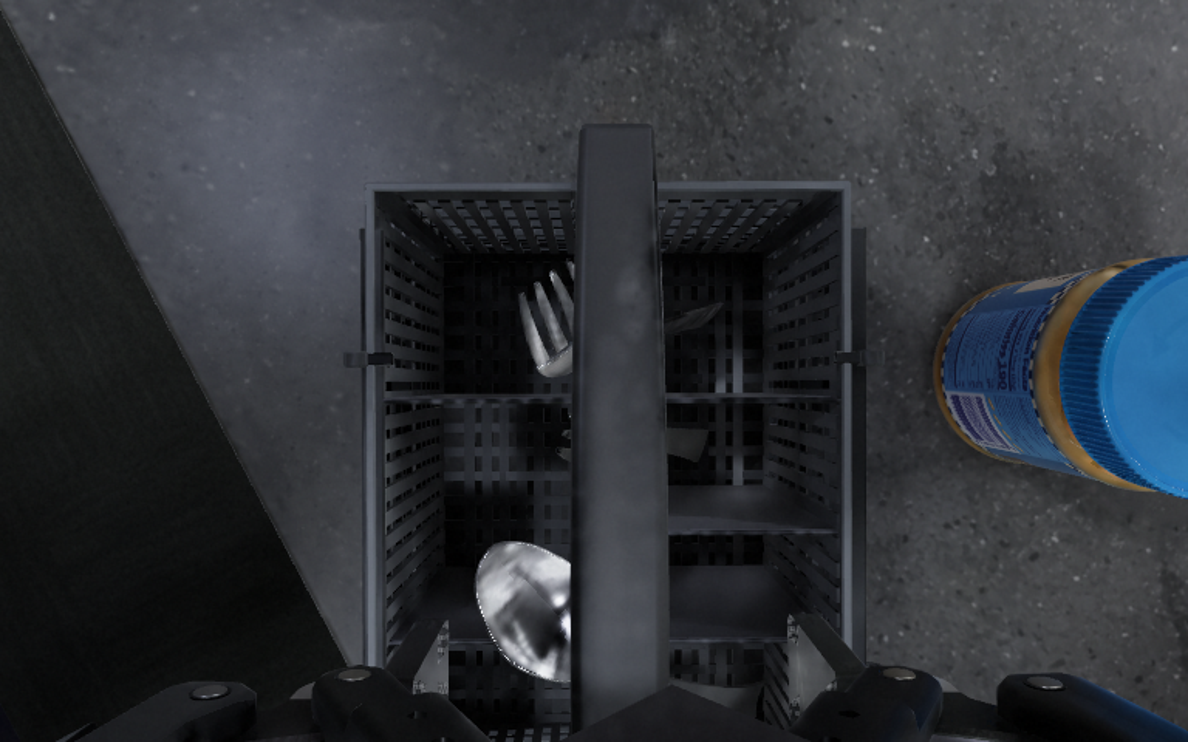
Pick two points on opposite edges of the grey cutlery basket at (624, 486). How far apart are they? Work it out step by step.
Physical span: about 15.4 cm
Opposite edges: (361, 440), (865, 422)
Span in the image = sqrt((865 - 361)^2 + (440 - 422)^2) = 504 px
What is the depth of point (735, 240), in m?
0.37
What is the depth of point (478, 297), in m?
0.41
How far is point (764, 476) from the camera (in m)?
0.40
